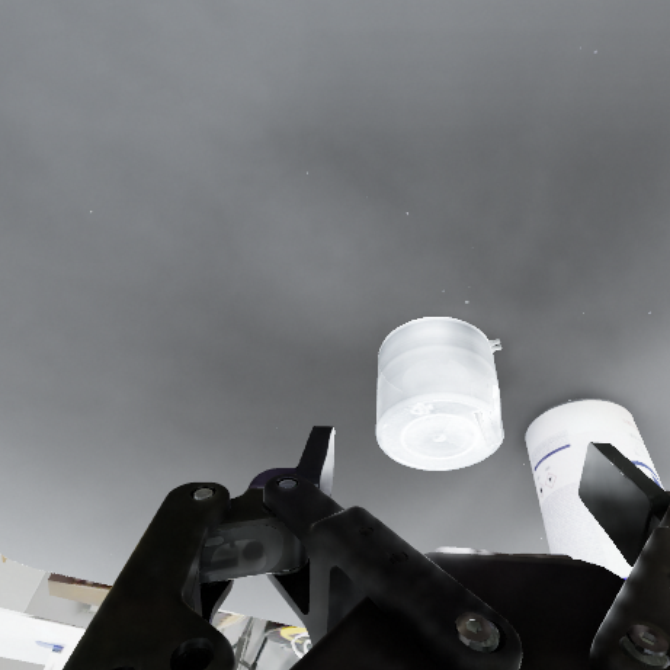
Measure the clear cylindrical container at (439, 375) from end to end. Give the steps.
Real size: about 7.5 cm
Opposite edges: (440, 317), (440, 470)
Size in the image = 470 - 317 = 153 px
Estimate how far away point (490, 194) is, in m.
0.170
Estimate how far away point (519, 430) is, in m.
0.276
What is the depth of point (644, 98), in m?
0.145
